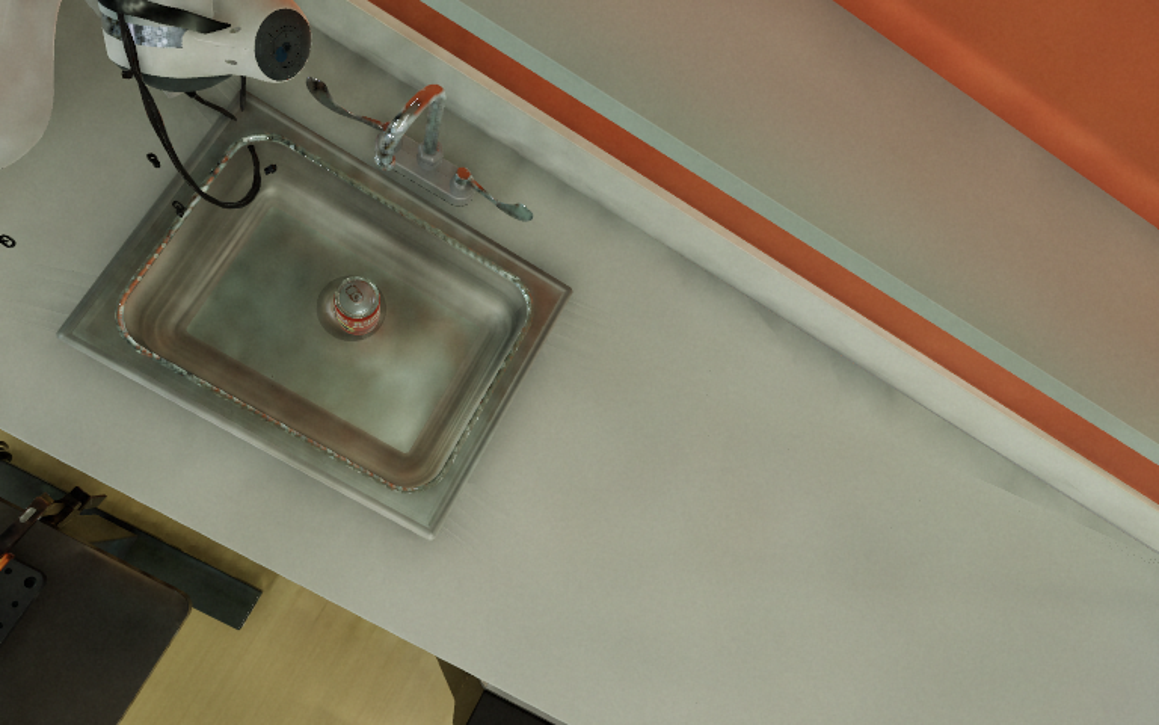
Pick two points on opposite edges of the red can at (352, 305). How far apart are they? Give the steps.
Physical size: about 5.4 cm
Endpoints: (335, 305), (379, 305)
Apparent size = 379 - 335 = 44 px
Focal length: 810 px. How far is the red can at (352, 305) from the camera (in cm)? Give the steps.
Distance = focal length * physical size / apparent size = 810 * 5.4 / 44 = 99.4 cm
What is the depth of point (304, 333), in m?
1.082
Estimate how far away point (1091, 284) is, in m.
0.646
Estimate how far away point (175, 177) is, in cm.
96.6
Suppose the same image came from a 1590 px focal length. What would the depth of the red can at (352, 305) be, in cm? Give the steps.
Distance = focal length * physical size / apparent size = 1590 * 5.4 / 44 = 195.1 cm
